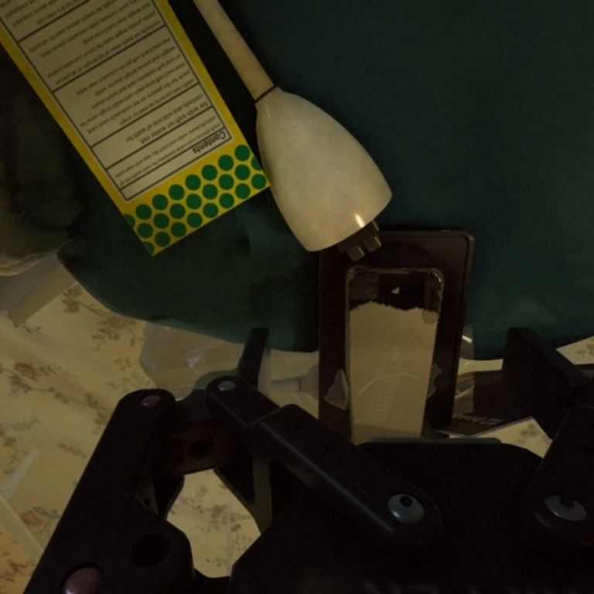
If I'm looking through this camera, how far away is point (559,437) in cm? Approximately 8.6 centimeters.
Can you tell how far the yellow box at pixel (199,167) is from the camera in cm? Estimated at 13.3 centimeters.
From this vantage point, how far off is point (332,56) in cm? It's roughly 13.4 centimeters from the lens.
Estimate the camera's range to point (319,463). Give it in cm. It's roughly 8.0 centimeters from the lens.
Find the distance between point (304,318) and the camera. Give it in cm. That's 19.5 centimeters.
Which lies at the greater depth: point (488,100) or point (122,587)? Farther: point (488,100)
